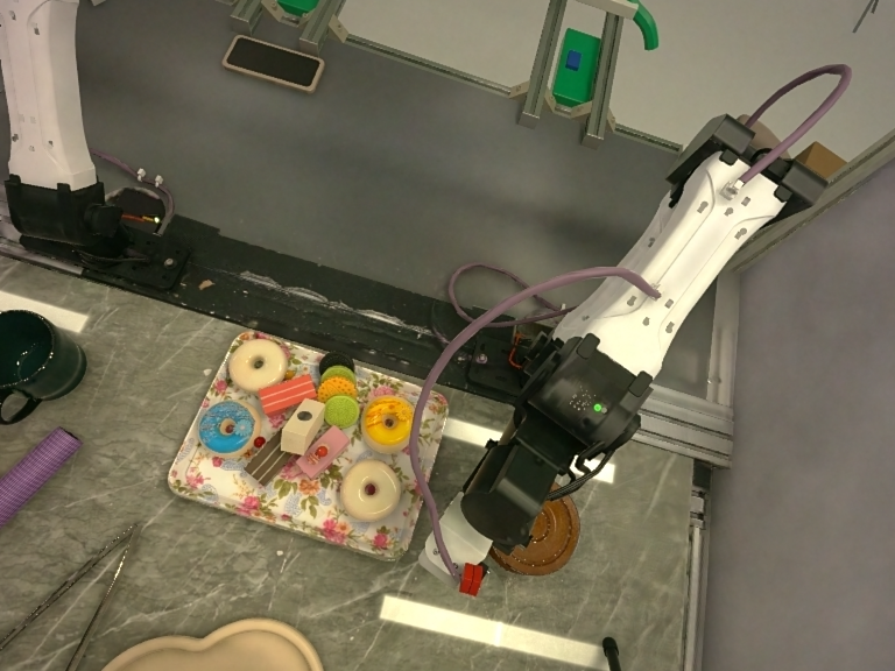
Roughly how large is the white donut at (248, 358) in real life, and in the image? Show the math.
Real span: about 6.5 cm
Edge pixels: (246, 342), (267, 387)
Span in pixels = sqrt((267 - 246)^2 + (387 - 342)^2) = 50 px
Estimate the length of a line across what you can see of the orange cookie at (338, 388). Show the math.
Real span: about 4.7 cm
Edge pixels: (318, 391), (355, 386)
Span in pixels = sqrt((355 - 318)^2 + (391 - 386)^2) = 37 px
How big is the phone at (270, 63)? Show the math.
Real span: about 15.2 cm
Edge pixels: (227, 50), (319, 78)
Span in pixels = sqrt((319 - 227)^2 + (78 - 50)^2) = 96 px
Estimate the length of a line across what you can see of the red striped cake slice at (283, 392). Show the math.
Real span: about 6.4 cm
Edge pixels: (261, 400), (312, 383)
Span in pixels = sqrt((312 - 261)^2 + (400 - 383)^2) = 54 px
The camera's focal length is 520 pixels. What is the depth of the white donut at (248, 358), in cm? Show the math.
Depth = focal length * real span / span in pixels = 520 * 6.5 / 50 = 67.6 cm
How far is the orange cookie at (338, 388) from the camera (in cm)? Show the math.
Depth = focal length * real span / span in pixels = 520 * 4.7 / 37 = 66.1 cm
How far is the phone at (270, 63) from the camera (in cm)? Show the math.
Depth = focal length * real span / span in pixels = 520 * 15.2 / 96 = 82.3 cm
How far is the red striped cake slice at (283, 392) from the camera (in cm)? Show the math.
Depth = focal length * real span / span in pixels = 520 * 6.4 / 54 = 61.6 cm
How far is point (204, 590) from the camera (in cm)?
59.3
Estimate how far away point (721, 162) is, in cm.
39.3
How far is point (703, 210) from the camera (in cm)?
39.4
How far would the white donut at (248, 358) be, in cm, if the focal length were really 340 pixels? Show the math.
Depth = focal length * real span / span in pixels = 340 * 6.5 / 50 = 44.2 cm
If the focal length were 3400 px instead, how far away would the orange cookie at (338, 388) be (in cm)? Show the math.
Depth = focal length * real span / span in pixels = 3400 * 4.7 / 37 = 431.9 cm
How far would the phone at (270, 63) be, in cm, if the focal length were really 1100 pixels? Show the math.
Depth = focal length * real span / span in pixels = 1100 * 15.2 / 96 = 174.2 cm
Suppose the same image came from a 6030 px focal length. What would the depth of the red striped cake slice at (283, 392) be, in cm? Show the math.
Depth = focal length * real span / span in pixels = 6030 * 6.4 / 54 = 714.7 cm
